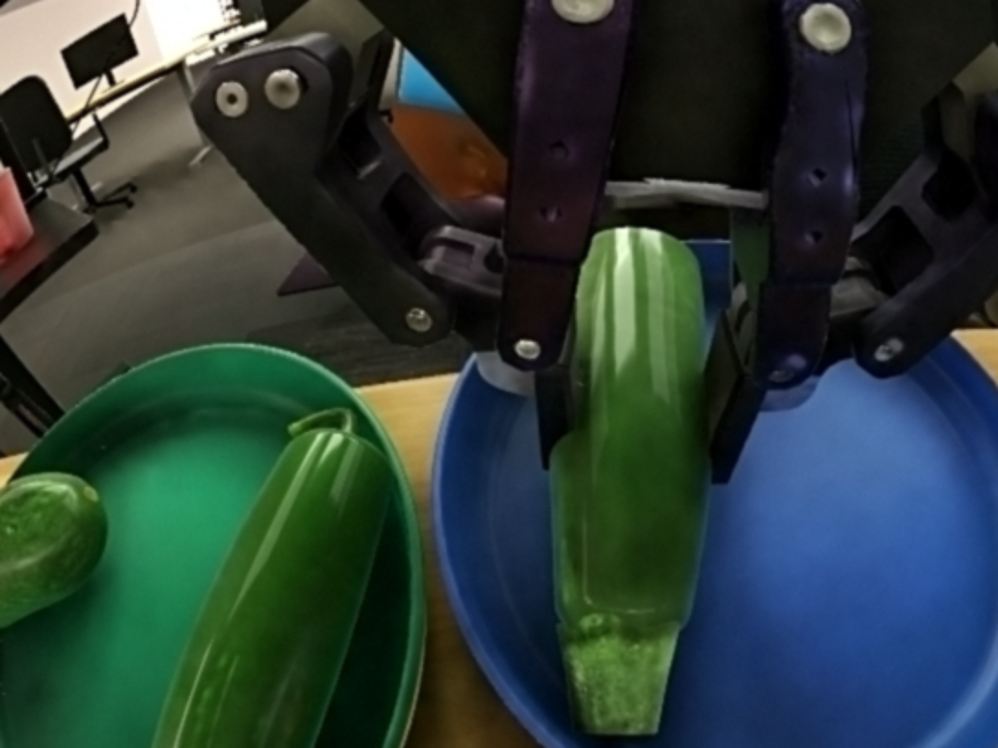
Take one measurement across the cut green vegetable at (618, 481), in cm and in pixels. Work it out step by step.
True size: about 3.5 cm
Edge pixels: (549, 481), (710, 481)
Size in the image = 710 - 549 = 161 px
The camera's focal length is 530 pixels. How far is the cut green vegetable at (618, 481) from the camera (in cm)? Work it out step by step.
Depth = focal length * true size / size in the image = 530 * 3.5 / 161 = 11.5 cm
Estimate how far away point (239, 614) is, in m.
0.084
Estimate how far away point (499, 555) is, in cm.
12.8
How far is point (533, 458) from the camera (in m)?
0.145
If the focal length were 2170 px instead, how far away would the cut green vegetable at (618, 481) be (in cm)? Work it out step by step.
Depth = focal length * true size / size in the image = 2170 * 3.5 / 161 = 47.2 cm
